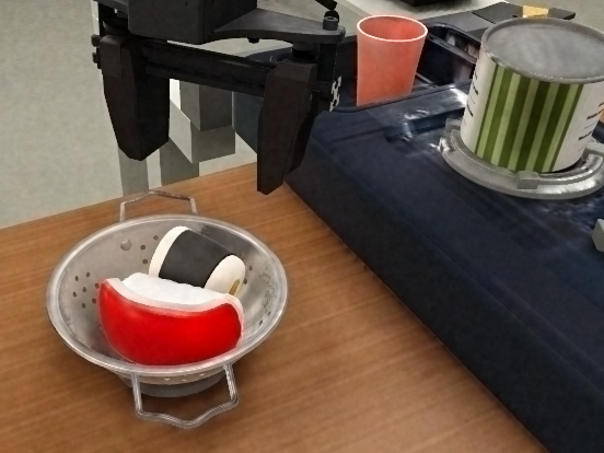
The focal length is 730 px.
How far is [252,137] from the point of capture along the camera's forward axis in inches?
17.90

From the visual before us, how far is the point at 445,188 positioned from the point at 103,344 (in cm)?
17.4

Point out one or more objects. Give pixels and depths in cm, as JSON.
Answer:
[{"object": "sushi", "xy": [194, 262], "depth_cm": 29.9}, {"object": "silver colander", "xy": [114, 243], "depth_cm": 32.3}, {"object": "pink plastic cup", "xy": [396, 43], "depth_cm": 42.8}, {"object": "can", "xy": [571, 76], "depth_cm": 33.4}]

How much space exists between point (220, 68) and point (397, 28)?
22.5cm

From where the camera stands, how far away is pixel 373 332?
336 millimetres

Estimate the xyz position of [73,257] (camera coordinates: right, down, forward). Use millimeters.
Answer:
(-97, 13, 305)

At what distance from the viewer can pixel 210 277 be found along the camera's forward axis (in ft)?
0.979

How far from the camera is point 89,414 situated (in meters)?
0.287

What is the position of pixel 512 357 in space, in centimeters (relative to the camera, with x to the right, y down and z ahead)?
(8.3, 5.1, 28.8)

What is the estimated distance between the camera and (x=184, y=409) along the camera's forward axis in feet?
0.959

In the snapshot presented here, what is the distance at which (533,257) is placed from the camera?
0.311 metres

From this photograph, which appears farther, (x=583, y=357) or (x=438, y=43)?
(x=438, y=43)

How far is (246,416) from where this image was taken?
0.957ft

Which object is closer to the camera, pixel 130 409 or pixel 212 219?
pixel 130 409

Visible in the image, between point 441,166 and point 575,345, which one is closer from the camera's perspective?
point 575,345

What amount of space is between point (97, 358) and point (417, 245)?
147 mm

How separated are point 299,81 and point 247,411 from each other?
134 millimetres

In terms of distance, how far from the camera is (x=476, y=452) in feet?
0.934
